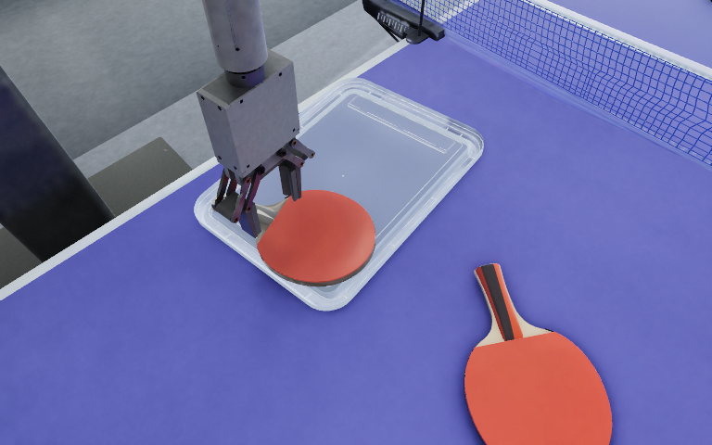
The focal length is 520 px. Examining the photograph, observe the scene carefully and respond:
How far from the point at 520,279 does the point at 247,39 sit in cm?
45.5

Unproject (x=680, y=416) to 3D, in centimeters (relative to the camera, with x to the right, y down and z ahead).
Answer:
(35.3, 21.2, 56.1)

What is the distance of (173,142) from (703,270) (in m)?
1.81

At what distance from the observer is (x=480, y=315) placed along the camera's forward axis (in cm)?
65.3

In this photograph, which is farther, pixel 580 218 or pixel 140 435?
pixel 580 218

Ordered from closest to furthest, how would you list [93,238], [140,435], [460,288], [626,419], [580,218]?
[626,419]
[140,435]
[460,288]
[580,218]
[93,238]

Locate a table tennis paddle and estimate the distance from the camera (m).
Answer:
(566, 407), 0.564 m

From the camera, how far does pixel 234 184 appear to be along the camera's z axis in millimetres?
583

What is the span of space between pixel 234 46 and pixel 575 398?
504mm

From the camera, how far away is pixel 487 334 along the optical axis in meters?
0.64

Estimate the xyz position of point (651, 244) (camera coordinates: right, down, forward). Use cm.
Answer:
(39.7, 2.9, 69.3)

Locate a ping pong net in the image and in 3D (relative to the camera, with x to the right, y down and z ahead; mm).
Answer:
(416, 20), at (121, -402, 1027)

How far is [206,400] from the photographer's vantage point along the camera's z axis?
0.62 metres

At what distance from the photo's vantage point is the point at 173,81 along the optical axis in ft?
7.36

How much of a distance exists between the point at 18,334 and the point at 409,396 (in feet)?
1.74

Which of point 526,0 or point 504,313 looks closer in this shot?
point 504,313

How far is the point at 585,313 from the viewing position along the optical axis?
642 millimetres

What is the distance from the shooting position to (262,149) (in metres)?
0.54

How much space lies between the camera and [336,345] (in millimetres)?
646
